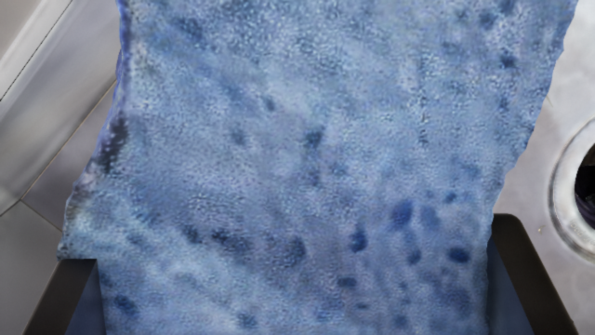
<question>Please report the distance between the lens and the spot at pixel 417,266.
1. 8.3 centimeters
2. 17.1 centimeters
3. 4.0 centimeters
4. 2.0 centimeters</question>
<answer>1.</answer>
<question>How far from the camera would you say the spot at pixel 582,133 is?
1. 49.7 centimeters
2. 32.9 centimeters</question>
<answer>2.</answer>
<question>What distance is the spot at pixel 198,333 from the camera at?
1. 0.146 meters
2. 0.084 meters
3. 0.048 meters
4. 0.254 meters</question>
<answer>2.</answer>
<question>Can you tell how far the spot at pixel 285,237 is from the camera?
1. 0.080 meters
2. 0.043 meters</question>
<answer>1.</answer>
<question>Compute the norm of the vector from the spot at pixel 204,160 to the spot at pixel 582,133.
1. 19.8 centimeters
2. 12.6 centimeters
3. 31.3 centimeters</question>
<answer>3.</answer>
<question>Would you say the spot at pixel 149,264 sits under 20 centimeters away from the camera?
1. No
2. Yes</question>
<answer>2.</answer>
